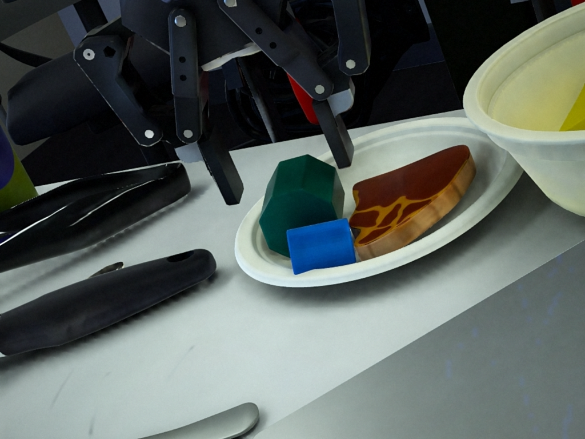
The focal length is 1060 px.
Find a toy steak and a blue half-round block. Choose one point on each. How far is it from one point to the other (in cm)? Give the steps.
Toy steak: pixel (436, 178), depth ≈ 51.2 cm
Blue half-round block: pixel (308, 246), depth ≈ 48.5 cm
Gap in the image plane ≈ 7.0 cm
Depth gap = 51.2 - 48.5 = 2.7 cm
Distance = √(gap in the image plane² + depth gap²) = √(7.0² + 2.7²) = 7.5 cm
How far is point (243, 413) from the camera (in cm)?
42.5
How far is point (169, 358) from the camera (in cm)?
49.7
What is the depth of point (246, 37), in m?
0.488
